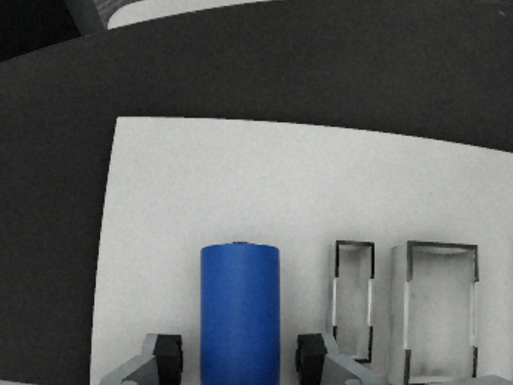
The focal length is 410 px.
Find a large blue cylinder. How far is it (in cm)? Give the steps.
Location: (232, 319)
Opposite edges: (199, 317), (279, 317)
Size in the image = 279 − 199 = 80 px
Actual size ≈ 3.2 cm
Distance from the camera = focal length × actual size ÷ size in the image = 410 × 3.2 ÷ 80 = 16.4 cm
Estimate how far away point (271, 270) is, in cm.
15.9
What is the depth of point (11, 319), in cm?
19.1
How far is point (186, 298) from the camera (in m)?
0.185
